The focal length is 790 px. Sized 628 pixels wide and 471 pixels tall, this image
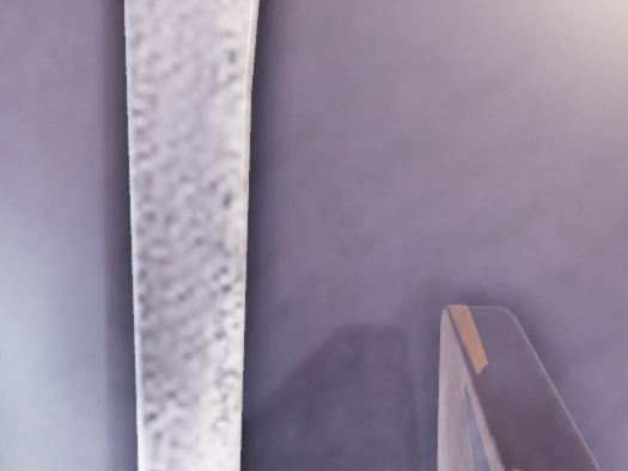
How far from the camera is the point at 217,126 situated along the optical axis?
3.00 inches

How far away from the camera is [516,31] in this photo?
85 mm

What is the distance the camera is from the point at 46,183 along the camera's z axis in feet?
0.29

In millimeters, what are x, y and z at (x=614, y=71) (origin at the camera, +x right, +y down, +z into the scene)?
(33, -18, 85)

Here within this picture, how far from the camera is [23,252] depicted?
3.49 inches

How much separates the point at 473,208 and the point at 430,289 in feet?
0.03

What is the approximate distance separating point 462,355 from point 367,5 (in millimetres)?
41

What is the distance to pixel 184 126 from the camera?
0.250 ft

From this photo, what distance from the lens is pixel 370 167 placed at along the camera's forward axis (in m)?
0.09

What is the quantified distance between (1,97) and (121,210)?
18 millimetres

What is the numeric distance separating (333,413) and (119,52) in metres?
0.05

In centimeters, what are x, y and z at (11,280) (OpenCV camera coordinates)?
(-3.4, 0.5, 8.9)

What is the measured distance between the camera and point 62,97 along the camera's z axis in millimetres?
86

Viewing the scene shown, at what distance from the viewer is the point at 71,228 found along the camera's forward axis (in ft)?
0.29

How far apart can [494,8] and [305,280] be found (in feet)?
0.12

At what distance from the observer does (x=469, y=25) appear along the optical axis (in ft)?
0.28

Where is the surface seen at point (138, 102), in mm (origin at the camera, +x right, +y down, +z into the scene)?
(-17, -13, 76)

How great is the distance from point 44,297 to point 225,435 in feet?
0.09
